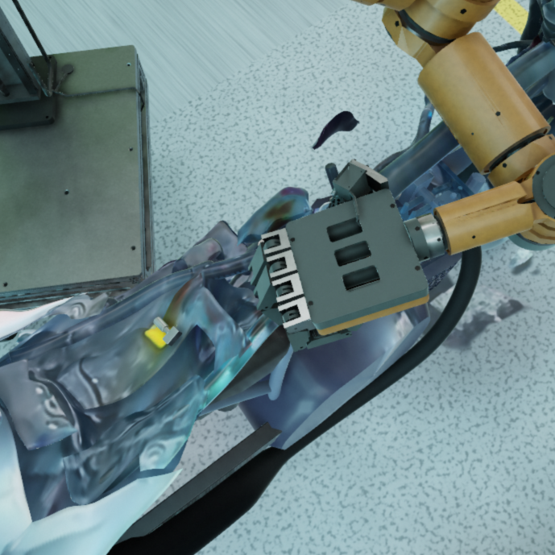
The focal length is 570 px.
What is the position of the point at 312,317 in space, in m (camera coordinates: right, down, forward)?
(0.035, 0.040, 0.560)

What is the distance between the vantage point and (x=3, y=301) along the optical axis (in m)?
1.203

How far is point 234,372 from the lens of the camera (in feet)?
2.347

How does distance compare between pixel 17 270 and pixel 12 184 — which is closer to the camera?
pixel 17 270

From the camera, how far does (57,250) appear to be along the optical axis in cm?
114.1

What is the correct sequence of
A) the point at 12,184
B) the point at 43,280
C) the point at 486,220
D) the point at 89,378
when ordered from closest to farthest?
the point at 486,220, the point at 89,378, the point at 43,280, the point at 12,184

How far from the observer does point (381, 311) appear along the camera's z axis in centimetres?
56.3

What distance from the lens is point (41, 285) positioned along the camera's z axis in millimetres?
1112

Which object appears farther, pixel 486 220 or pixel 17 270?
pixel 17 270

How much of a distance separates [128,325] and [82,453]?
17.3cm

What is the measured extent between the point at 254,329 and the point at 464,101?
0.367 metres

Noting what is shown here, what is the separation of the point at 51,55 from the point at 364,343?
3.243 feet

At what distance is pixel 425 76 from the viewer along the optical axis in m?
0.644

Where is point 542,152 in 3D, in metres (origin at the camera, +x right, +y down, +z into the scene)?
(0.275, -0.130, 0.590)

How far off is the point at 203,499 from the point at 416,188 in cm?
64.6

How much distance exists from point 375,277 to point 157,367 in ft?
1.030

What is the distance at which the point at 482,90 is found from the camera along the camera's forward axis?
606mm

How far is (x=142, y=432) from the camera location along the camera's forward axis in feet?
2.253

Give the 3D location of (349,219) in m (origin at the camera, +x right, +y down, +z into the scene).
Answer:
(0.076, -0.061, 0.598)

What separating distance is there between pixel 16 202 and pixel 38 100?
255mm

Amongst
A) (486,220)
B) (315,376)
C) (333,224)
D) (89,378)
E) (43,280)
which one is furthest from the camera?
(43,280)

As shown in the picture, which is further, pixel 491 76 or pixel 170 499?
pixel 170 499

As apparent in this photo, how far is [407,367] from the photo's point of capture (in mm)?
1169
